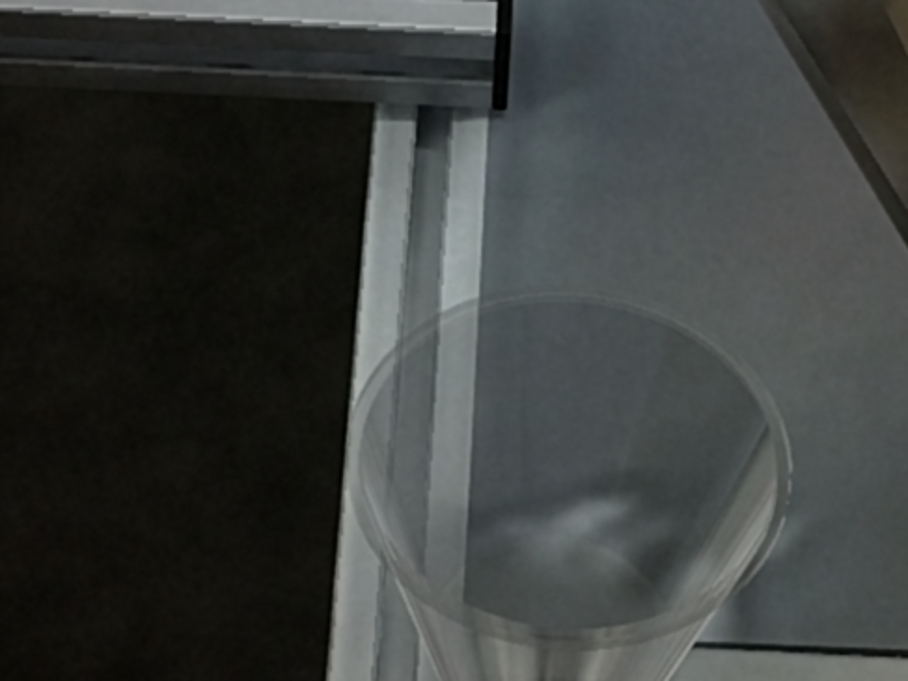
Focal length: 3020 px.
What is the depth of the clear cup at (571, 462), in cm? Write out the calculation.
Actual size ~ 8.9 cm
Edge pixels: (425, 646), (688, 317)
Size in the image = sqrt((688 - 425)**2 + (646 - 317)**2) = 421 px
Distance = focal length * actual size / size in the image = 3020 * 8.9 / 421 = 63.8 cm
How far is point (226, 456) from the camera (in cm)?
158.2
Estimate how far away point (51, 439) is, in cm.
158.1
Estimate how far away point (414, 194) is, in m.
0.752
